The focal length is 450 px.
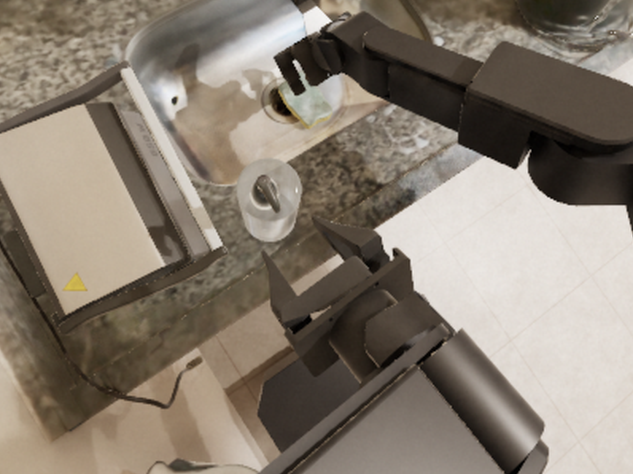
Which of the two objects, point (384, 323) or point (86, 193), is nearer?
point (384, 323)

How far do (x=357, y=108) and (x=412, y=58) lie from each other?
365 mm

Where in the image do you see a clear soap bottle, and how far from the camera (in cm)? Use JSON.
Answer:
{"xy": [267, 218], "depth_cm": 50.6}

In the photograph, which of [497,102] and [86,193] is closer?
[497,102]

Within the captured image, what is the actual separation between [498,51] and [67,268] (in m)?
0.534

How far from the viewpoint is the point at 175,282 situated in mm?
547

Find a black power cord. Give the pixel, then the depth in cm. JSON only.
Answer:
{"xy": [164, 406], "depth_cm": 61.9}

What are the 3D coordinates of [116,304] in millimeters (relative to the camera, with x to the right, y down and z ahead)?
(-229, 77, 532)

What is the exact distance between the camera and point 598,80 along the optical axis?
0.411m

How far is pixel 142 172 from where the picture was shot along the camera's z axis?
1.896ft

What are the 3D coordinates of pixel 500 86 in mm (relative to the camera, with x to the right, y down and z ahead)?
(185, -151, 431)

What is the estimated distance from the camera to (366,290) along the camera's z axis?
1.008 feet

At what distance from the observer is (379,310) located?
300mm

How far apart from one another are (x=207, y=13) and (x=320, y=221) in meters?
0.533

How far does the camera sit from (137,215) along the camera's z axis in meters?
0.554

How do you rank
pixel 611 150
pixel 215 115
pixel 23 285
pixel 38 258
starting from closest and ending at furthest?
pixel 611 150
pixel 38 258
pixel 23 285
pixel 215 115

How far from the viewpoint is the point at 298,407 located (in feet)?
4.293

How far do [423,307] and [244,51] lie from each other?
2.327ft

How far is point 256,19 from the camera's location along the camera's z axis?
0.808 meters
